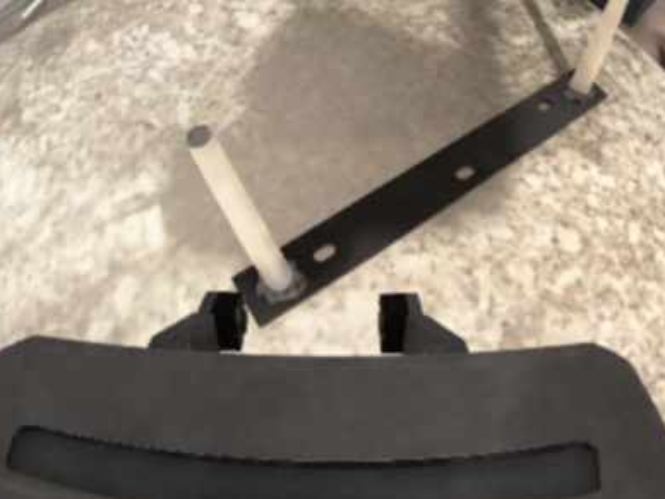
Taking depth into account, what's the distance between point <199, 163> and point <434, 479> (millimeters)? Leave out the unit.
127
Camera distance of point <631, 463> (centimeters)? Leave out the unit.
8.2
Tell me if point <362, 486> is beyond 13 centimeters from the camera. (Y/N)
N
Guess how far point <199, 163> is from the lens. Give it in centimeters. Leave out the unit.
15.7
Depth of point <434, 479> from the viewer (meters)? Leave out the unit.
0.089
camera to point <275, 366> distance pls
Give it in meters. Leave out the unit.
0.120
